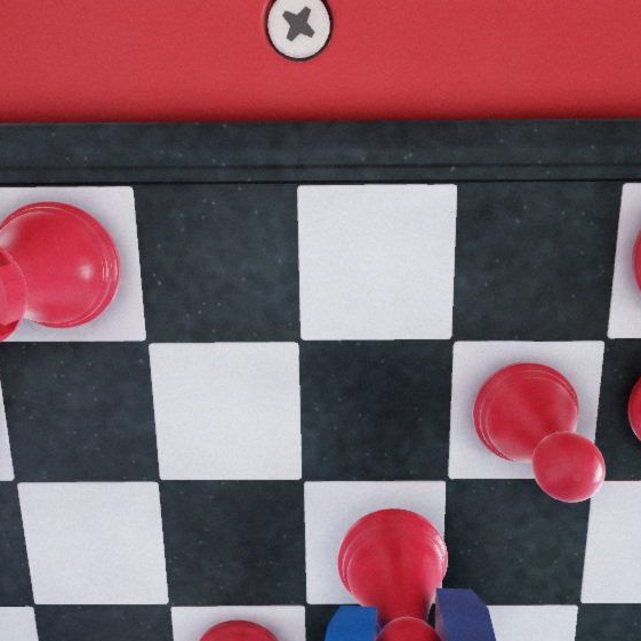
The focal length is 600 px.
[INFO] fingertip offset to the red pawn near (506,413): 2.7 centimeters right, 2.2 centimeters up and 1.3 centimeters forward
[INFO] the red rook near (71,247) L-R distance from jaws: 2.9 centimeters left
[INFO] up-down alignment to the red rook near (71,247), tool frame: 4.4 centimeters up
